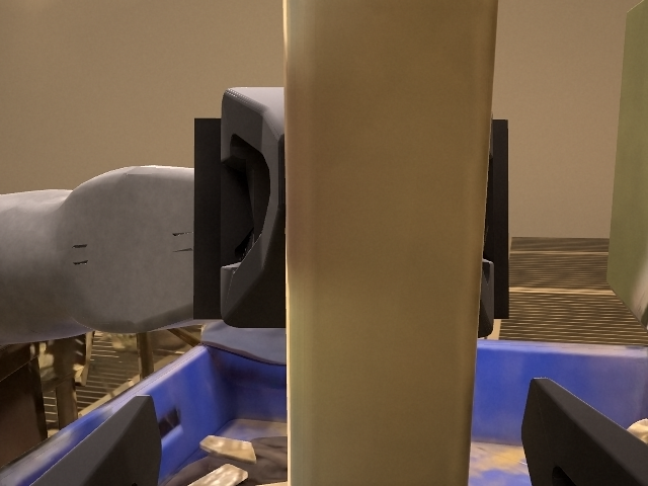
How should the jaws travel relative to themselves to get to pixel (233,141)?
=> 26 millimetres to the left, 23 millimetres up, 76 millimetres forward
tool tip to pixel (367,104), distance please
=> 55 millimetres
How far the fingers are from pixel (356,109)?
=> 54 millimetres
